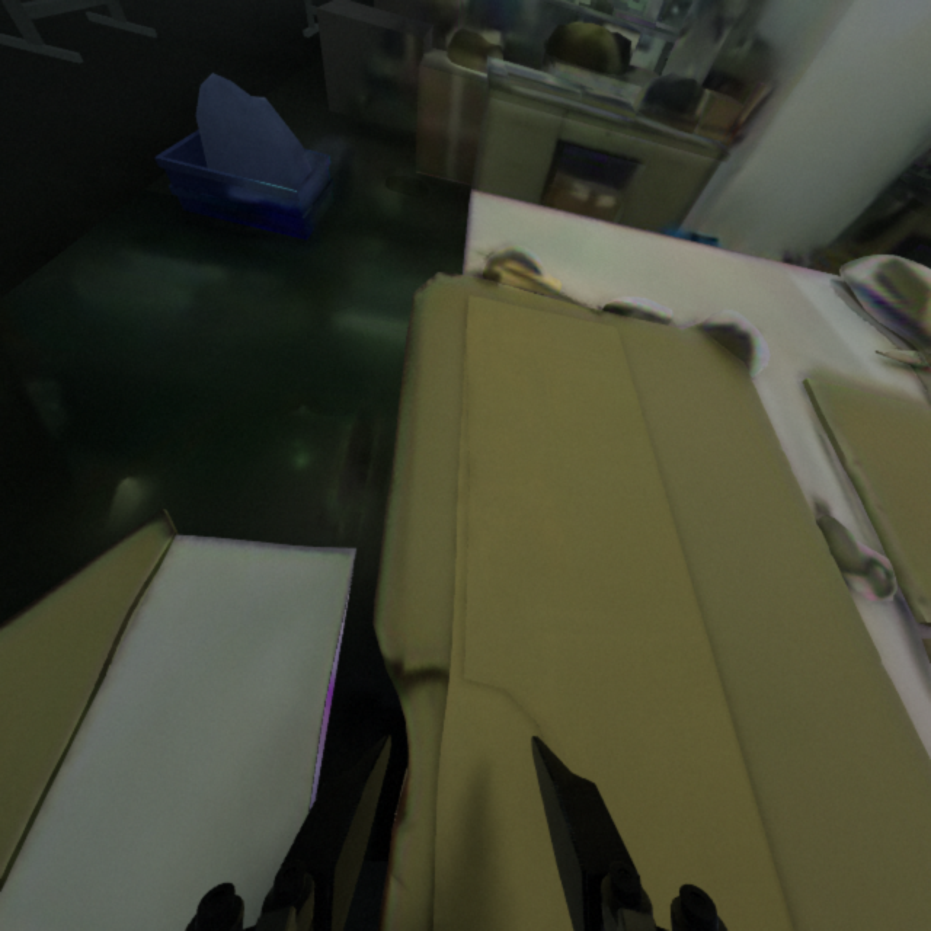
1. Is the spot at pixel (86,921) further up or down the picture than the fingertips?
down
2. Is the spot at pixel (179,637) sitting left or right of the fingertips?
left
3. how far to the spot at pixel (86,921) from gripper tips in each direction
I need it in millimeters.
left: 216; down: 139; forward: 75
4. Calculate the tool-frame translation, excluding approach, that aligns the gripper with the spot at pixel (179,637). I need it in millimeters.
left: 236; down: 10
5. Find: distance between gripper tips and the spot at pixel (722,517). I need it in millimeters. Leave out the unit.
280
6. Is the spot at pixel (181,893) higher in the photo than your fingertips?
no
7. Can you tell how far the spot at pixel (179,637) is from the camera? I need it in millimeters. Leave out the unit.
273
